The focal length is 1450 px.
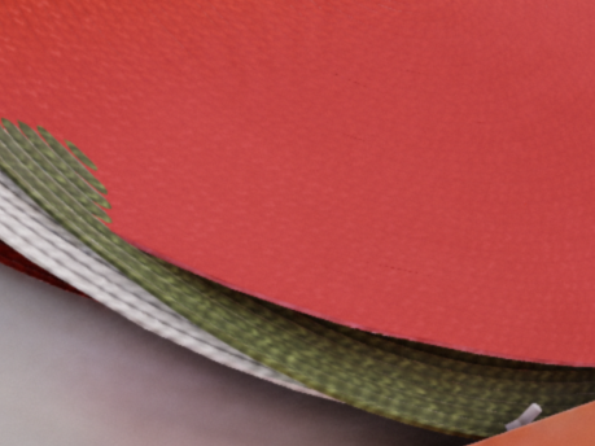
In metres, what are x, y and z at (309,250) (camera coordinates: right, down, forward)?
(0.003, 0.008, 0.420)

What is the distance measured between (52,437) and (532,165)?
0.635ft

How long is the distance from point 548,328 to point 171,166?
122 mm

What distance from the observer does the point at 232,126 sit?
45.1 cm

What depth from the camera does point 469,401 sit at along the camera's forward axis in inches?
16.24

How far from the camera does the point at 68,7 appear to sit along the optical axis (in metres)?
0.459

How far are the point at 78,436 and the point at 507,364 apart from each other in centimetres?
12.8

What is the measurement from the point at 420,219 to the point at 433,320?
4.5cm

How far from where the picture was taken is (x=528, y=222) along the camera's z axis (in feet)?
1.526

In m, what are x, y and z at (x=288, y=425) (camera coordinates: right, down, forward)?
(-0.003, 0.057, 0.404)

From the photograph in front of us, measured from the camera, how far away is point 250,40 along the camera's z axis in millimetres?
482

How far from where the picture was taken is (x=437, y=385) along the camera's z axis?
41.3 cm

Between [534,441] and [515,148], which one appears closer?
[534,441]

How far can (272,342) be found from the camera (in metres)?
0.399

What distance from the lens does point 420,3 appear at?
1.725ft
